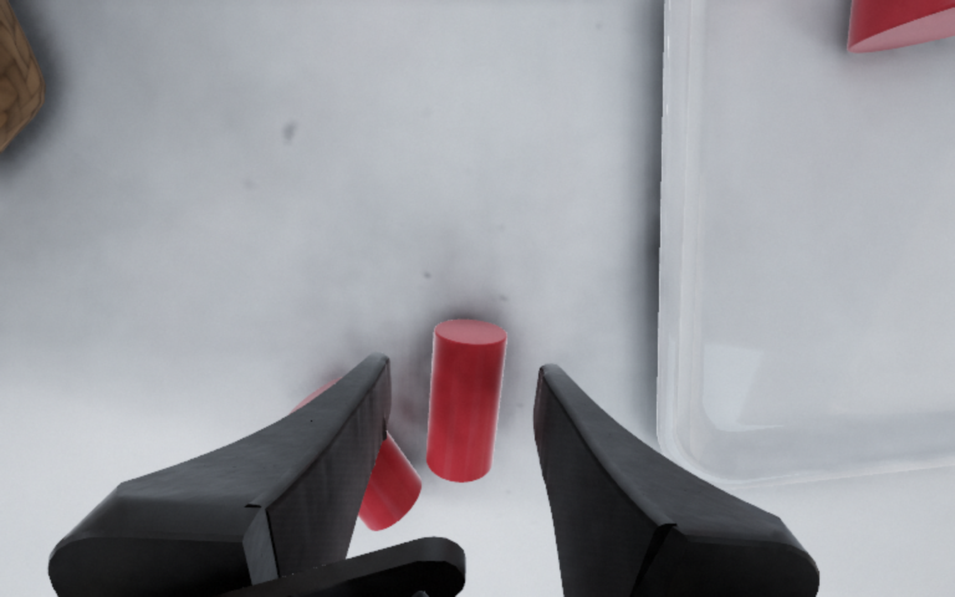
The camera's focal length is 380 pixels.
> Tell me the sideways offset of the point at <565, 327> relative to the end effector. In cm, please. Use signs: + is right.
3.6
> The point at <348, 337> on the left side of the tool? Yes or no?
Yes
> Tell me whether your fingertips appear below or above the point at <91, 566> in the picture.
Above
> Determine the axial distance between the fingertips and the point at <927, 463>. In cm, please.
0.8
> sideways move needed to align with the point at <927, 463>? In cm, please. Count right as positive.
17.2
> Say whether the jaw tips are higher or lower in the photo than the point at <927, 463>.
Higher
